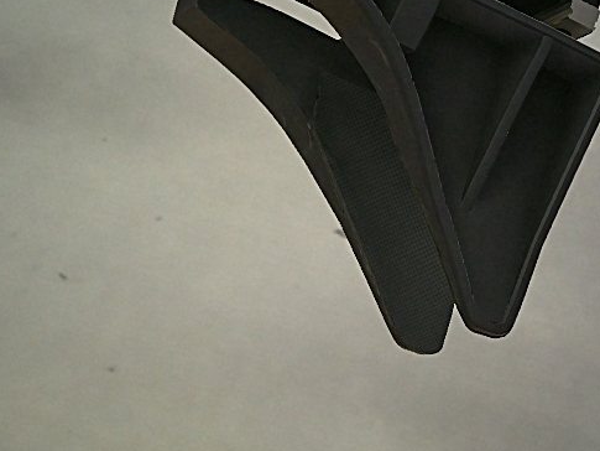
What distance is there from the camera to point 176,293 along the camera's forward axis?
32.07 inches

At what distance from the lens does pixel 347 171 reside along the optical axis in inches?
24.44

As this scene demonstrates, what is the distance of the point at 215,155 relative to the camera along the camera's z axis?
855 mm

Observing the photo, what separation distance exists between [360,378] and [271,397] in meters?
0.03

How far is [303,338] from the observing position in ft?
2.62

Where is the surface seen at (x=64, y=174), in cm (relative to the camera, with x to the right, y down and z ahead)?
(-9.2, -2.0, 85.5)

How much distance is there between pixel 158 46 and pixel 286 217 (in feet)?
0.35

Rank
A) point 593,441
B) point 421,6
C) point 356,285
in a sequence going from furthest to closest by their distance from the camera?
point 356,285, point 593,441, point 421,6

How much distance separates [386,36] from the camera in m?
0.57

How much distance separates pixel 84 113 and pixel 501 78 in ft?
1.03

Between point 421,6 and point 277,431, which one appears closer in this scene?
point 421,6

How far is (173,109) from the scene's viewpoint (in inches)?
34.30

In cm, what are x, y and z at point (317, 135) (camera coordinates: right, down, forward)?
(0.5, -2.5, 61.9)

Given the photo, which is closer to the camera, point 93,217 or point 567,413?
point 567,413

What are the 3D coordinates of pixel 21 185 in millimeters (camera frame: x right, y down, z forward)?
(-108, -16, 853)

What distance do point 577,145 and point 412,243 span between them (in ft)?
0.21

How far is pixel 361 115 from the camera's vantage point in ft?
2.06

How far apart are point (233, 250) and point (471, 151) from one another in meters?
0.25

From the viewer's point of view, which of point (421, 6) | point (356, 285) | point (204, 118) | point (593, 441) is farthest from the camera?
point (204, 118)

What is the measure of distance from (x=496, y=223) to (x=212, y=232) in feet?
0.85

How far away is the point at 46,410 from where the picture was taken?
0.79 meters

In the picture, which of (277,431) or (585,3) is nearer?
(585,3)

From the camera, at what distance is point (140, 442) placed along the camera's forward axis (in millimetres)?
775
